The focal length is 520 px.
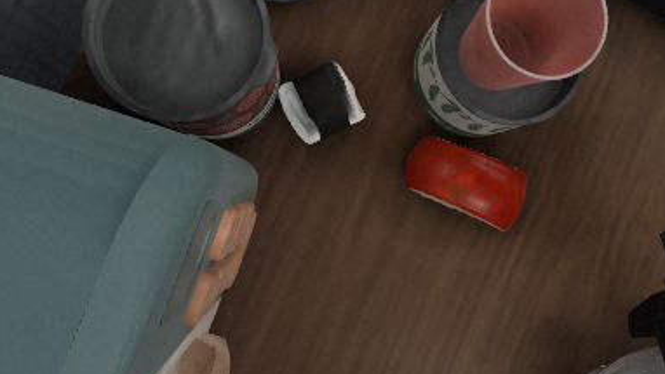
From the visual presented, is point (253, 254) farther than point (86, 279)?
Yes

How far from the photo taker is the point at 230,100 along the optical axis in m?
0.178

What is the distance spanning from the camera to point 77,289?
0.100 meters

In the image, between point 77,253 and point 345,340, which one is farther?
point 345,340

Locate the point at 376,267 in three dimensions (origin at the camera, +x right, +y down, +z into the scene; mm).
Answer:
(23, 40, 260)

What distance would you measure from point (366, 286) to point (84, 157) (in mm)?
174

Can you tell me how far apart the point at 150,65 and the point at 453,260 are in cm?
16.9

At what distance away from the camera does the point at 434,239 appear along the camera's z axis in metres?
0.262

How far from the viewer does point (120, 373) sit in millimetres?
102

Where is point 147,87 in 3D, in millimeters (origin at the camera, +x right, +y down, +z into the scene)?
(-66, -35, 185)

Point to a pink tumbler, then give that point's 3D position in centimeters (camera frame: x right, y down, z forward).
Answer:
[509,32], at (7.7, -6.7, 21.7)

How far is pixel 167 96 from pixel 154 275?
0.098 meters

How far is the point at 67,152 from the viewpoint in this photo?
110 millimetres

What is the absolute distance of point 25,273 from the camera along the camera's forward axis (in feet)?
0.327

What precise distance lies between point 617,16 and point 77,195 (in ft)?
0.908

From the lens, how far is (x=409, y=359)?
26.1 cm

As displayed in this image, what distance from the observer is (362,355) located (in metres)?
0.260
